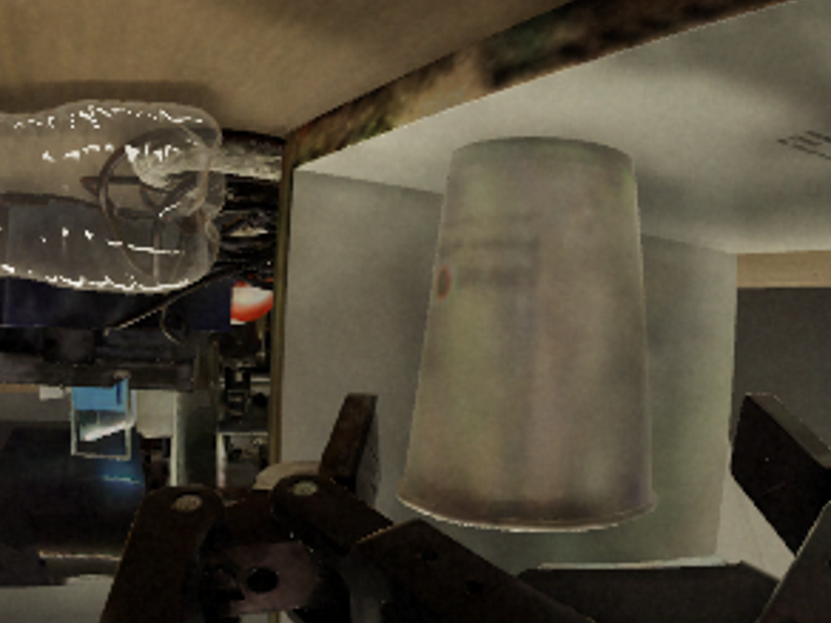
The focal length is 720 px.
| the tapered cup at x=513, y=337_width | 6.6cm. |
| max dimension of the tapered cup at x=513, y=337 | 10.9cm. |
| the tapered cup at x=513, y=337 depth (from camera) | 19.0cm. |
